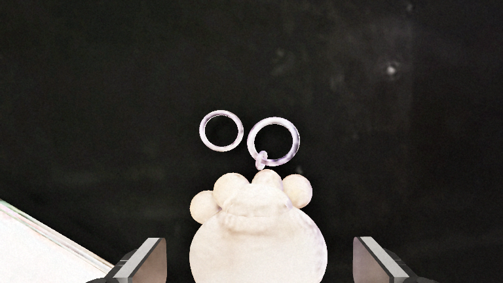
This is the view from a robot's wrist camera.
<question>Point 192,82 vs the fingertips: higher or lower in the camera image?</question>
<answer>higher</answer>
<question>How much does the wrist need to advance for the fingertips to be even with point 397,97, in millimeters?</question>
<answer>34mm</answer>
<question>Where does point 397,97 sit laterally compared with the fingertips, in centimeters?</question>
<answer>7.8cm right</answer>
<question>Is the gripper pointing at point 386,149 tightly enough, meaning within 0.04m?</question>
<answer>no</answer>
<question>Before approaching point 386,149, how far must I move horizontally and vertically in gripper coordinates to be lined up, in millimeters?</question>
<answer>73mm right, 46mm up</answer>
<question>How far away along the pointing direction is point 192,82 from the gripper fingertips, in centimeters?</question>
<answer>3.4cm</answer>
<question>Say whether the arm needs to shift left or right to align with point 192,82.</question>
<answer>left</answer>
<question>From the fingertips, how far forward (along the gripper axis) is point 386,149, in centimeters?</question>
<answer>3.4cm</answer>
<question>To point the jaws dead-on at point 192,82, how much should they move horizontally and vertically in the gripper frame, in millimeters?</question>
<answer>37mm left, 83mm up</answer>
